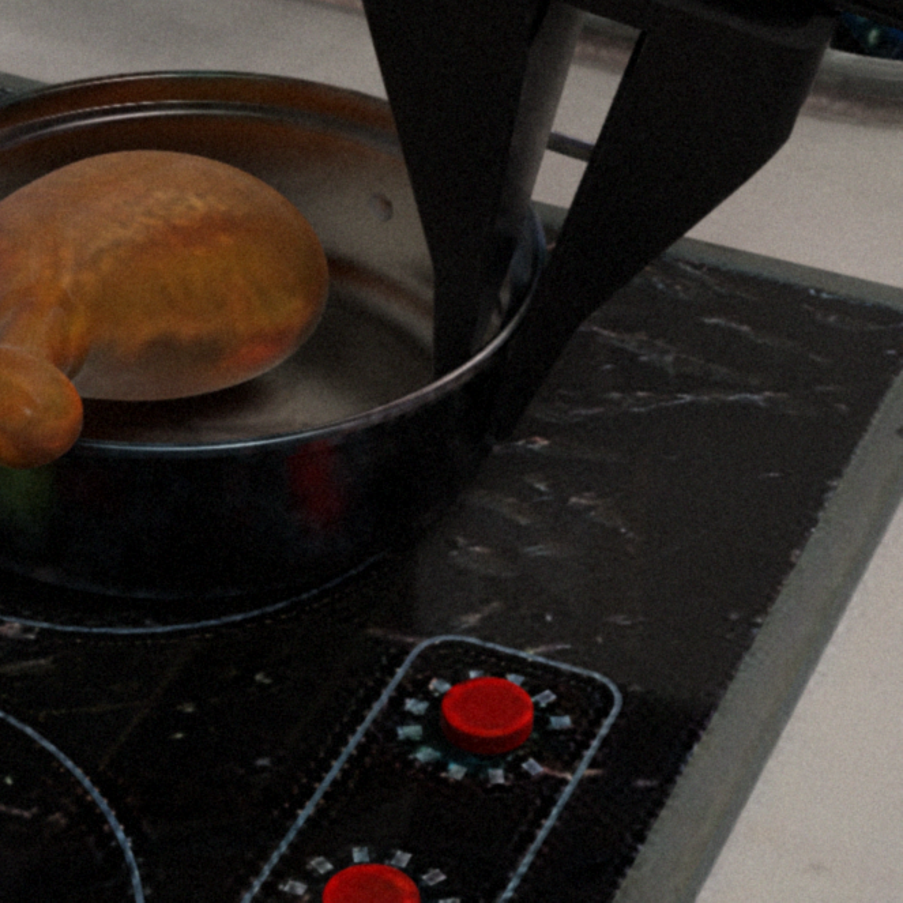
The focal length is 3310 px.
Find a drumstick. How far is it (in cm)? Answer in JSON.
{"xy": [164, 300], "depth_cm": 44.4}
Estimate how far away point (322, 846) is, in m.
0.410
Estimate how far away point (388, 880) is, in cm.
40.1
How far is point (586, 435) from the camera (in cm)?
47.9
